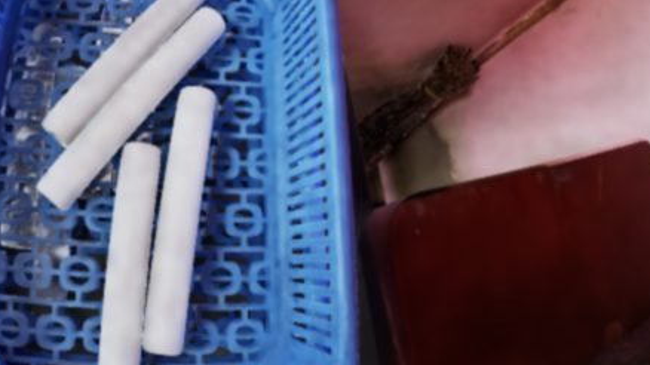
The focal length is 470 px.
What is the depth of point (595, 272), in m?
0.31
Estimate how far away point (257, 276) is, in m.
0.25
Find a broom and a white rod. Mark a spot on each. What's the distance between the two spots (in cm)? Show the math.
Broom: at (382, 125), depth ≈ 85.7 cm
White rod: at (156, 322), depth ≈ 21.0 cm
Offset across the image ≈ 28.1 cm
Depth offset = 85.7 − 21.0 = 64.7 cm
Distance = √(offset across the image² + depth offset²) = √(28.1² + 64.7²) = 70.5 cm
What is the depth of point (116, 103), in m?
0.24
